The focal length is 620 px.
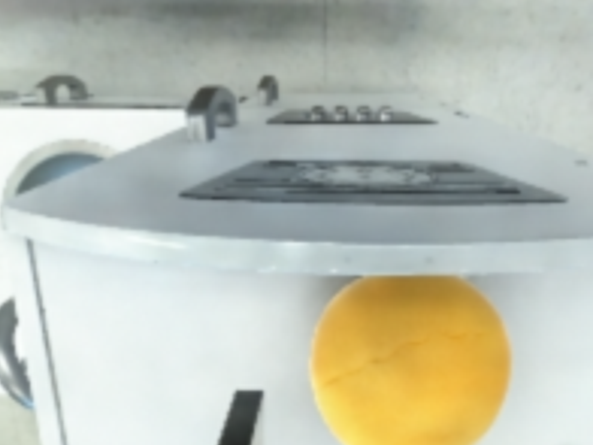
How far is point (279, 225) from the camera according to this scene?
18.4 cm

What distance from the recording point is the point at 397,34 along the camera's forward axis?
0.994m

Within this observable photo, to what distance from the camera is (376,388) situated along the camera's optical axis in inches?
6.67

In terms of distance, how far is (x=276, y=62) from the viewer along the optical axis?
3.329 ft

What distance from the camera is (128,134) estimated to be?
60.1cm

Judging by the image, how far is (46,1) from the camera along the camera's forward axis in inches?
40.03

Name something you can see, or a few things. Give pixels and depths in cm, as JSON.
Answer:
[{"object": "yellow ball", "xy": [400, 361], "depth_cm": 16.9}]

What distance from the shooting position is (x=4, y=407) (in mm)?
1190

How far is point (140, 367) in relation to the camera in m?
0.238

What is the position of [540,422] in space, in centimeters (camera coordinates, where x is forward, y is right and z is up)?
(23.4, 9.9, -8.1)

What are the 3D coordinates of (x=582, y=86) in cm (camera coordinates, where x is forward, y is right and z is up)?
(99.3, 45.5, 20.3)
